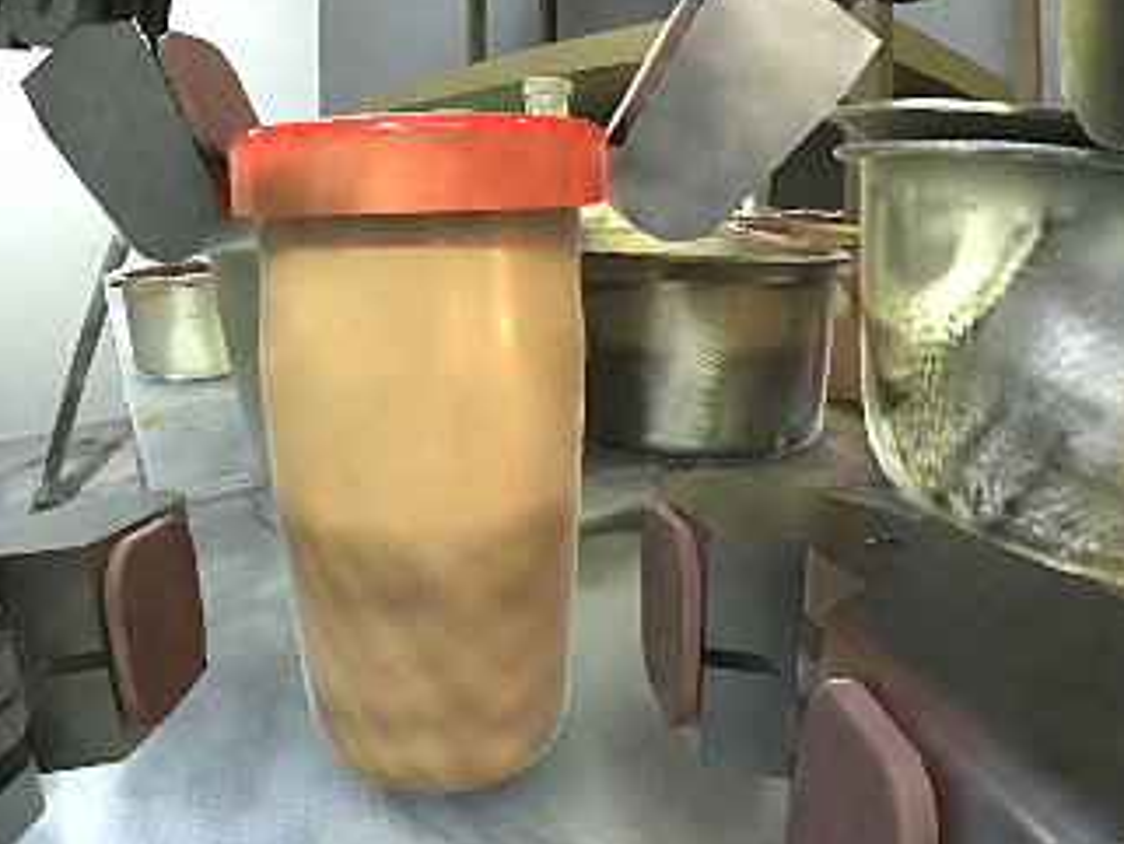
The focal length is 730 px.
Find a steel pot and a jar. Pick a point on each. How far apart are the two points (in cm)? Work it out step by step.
Steel pot: at (1087, 299), depth: about 17.8 cm
Jar: at (467, 386), depth: about 11.0 cm
Offset in the image plane: about 19.3 cm
Depth offset = 17.8 - 11.0 = 6.8 cm
Straight-line distance = sqrt(offset in the image plane^2 + depth offset^2) = sqrt(19.3^2 + 6.8^2) = 20.5 cm
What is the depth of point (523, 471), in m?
0.120
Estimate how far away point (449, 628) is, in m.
0.124
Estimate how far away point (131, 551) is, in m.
0.096
